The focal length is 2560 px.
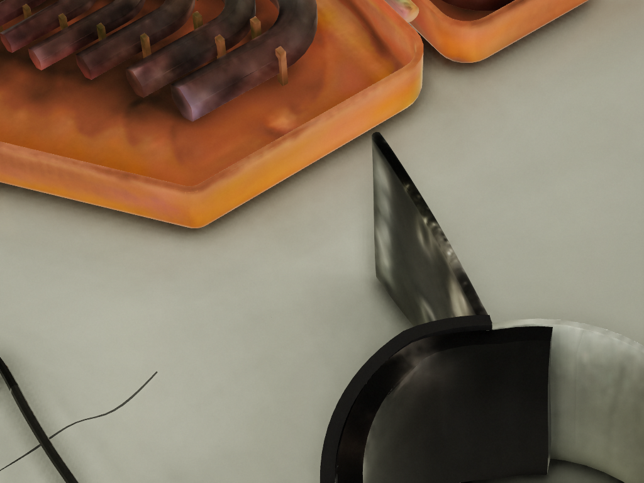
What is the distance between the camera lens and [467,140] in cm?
66.6

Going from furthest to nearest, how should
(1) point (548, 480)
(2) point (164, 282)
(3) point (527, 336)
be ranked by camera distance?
(2) point (164, 282), (1) point (548, 480), (3) point (527, 336)

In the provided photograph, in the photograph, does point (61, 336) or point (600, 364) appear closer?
point (600, 364)

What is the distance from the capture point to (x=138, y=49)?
0.674 m

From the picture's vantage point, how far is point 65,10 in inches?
26.73

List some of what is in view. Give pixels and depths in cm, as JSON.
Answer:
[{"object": "thin dark panel", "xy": [422, 245], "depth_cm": 59.1}]

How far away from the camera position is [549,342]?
561 mm

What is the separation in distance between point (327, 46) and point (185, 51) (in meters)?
0.040

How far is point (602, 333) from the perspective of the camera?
0.561 metres

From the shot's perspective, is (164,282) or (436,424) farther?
(164,282)

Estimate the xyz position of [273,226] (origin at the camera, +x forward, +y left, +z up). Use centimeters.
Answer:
(65.1, 1.2, 0.4)

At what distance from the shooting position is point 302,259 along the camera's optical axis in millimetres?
645

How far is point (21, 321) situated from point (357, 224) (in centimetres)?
8.8

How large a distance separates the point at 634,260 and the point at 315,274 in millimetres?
80

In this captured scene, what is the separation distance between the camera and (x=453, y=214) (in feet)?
2.136

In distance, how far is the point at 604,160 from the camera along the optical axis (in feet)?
2.164

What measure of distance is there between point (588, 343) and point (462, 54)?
0.133m

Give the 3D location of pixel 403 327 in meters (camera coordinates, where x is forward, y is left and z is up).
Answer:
(0.631, -0.020, -0.021)
